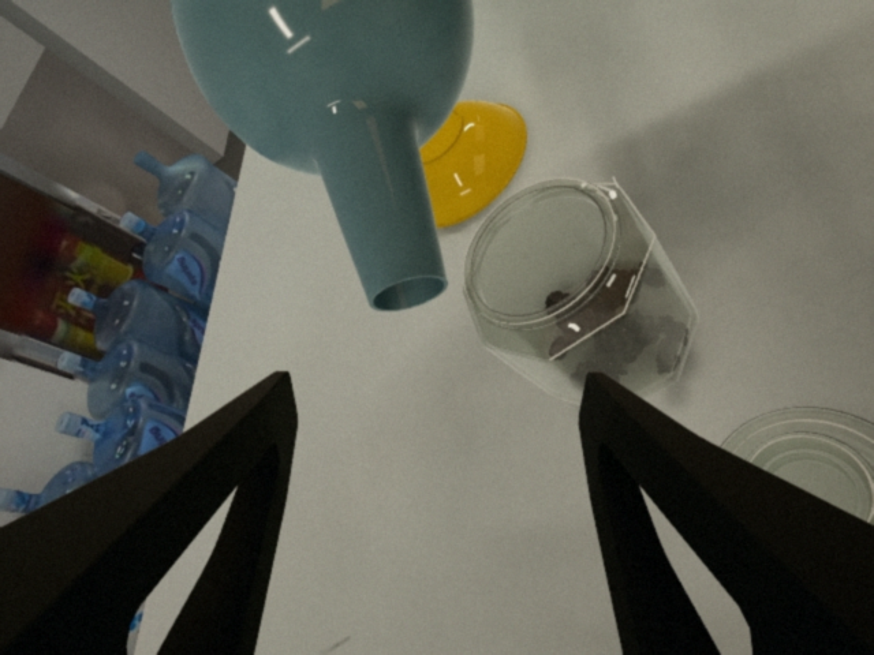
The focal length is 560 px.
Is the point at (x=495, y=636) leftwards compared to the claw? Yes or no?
no
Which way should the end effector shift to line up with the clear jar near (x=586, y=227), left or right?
right
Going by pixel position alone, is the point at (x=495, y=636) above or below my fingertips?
below
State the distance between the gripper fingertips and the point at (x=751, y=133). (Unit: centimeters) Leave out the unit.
39.7
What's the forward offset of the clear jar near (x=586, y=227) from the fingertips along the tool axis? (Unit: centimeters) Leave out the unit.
26.2
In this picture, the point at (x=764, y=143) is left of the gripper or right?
right
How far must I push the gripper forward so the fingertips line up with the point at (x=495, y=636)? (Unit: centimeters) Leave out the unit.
9.9
